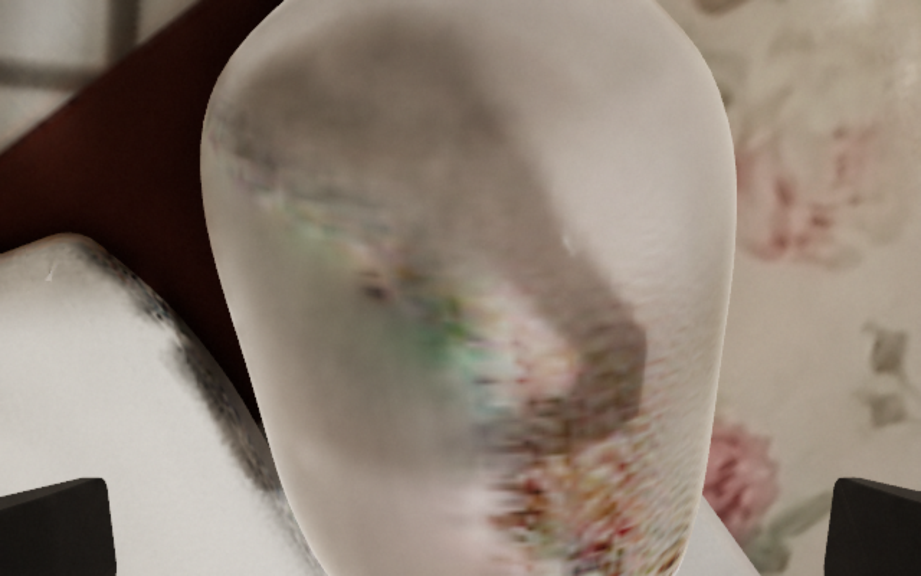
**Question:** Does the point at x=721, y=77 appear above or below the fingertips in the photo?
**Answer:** Above.

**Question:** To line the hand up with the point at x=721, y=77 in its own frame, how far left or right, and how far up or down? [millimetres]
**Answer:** 56 millimetres right, 44 millimetres up.

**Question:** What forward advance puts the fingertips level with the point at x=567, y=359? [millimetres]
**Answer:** 23 millimetres.

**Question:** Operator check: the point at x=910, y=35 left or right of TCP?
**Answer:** Right.

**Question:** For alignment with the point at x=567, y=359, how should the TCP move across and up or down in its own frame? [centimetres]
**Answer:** 1.4 centimetres right, 1.3 centimetres up.

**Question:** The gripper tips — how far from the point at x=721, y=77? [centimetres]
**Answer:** 13.3 centimetres.

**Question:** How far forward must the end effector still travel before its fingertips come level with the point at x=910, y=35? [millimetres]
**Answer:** 122 millimetres.

